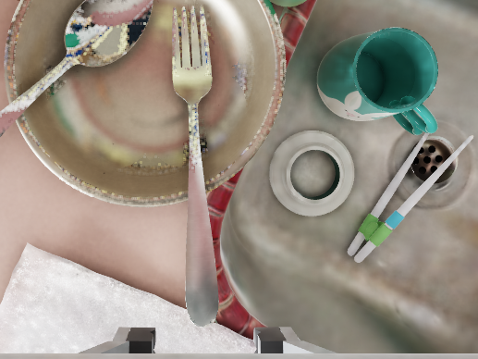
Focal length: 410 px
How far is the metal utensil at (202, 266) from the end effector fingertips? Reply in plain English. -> About 60 mm from the metal utensil at (202, 266).
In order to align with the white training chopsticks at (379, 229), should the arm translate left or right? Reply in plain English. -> Going by the photo, right.
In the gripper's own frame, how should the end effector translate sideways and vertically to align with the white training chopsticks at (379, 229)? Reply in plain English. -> You'd move 174 mm right and 16 mm up.
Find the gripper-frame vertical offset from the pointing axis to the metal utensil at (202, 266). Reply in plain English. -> Go 19 mm up.
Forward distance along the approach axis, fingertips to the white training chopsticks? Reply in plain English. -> 230 mm or so.
